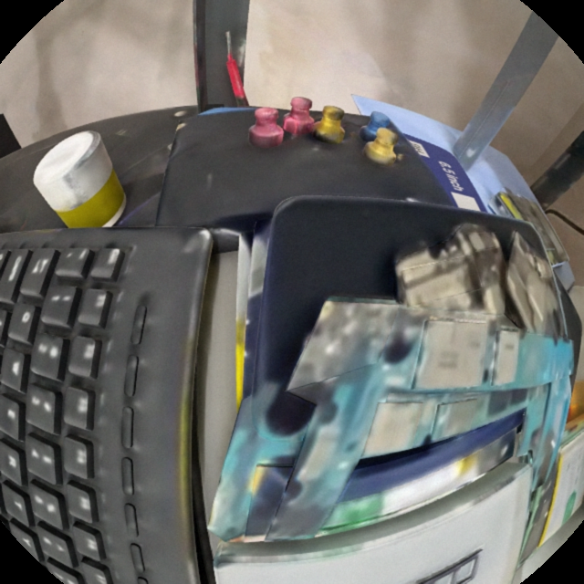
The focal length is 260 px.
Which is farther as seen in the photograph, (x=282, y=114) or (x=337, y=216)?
(x=282, y=114)

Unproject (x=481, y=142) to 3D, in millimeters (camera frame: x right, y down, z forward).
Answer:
(160, -126, 147)

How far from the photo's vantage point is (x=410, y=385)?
65 millimetres

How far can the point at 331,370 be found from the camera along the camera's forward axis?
63 mm

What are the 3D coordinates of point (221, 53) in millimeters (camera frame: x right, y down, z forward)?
(-50, -170, 120)

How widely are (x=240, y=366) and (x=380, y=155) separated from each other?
0.11 meters

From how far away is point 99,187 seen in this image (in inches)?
3.17

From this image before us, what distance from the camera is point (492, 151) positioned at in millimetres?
219

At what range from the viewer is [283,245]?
0.259 ft

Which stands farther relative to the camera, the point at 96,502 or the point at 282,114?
the point at 282,114

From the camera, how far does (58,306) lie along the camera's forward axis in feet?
0.20

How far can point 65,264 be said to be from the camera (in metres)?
0.07

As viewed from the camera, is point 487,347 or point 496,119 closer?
point 487,347

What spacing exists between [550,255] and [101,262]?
0.955 feet

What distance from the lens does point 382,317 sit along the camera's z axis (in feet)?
0.23

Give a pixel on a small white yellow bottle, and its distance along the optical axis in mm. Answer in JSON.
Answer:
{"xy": [99, 191], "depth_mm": 81}

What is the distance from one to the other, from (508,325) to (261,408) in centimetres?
9.6

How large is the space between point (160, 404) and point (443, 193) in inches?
5.93
